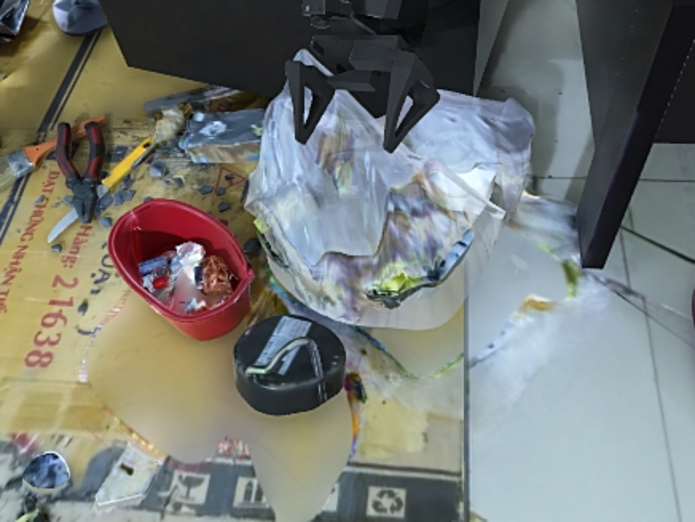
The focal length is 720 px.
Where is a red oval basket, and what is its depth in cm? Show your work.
Location: (171, 214)
Opposite edges: (127, 211), (244, 317)
Apparent size = √((244 - 127)² + (317 - 211)²) = 158 px
True size ≈ 20.1 cm
Depth = focal length × true size / apparent size = 720 × 20.1 / 158 = 91.6 cm
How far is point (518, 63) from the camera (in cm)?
116.7
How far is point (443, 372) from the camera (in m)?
0.854
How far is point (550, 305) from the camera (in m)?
0.909
